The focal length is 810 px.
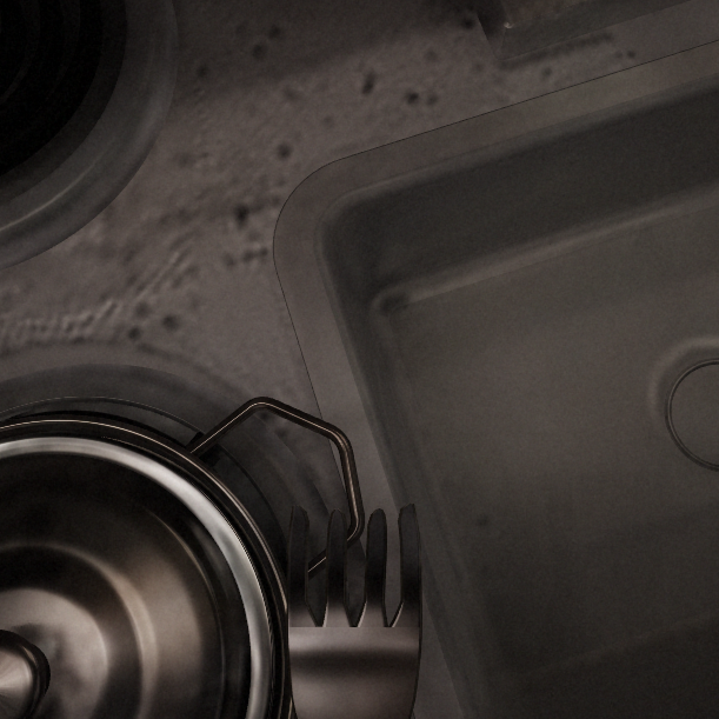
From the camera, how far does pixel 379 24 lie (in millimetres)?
241

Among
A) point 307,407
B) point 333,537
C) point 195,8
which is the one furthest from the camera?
point 195,8

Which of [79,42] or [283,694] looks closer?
[283,694]

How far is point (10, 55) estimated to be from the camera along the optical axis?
0.224 m

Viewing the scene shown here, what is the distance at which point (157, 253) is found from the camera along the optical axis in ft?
0.743

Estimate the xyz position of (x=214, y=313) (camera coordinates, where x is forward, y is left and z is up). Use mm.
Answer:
(222, 40, 13)

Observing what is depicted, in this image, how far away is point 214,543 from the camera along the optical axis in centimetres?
15.8

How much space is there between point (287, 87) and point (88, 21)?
5.7 centimetres

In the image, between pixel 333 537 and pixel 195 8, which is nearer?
pixel 333 537

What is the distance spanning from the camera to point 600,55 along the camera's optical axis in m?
0.235

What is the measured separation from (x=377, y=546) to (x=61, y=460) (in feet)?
0.222

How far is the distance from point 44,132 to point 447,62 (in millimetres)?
115

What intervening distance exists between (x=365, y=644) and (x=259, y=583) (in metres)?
0.028

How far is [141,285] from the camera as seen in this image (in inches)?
8.84

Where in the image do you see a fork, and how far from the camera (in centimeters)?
[364,656], 13.7 centimeters

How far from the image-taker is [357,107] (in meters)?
0.234

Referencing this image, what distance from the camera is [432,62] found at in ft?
0.777

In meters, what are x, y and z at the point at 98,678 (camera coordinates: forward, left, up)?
(0.146, 0.047, -0.057)
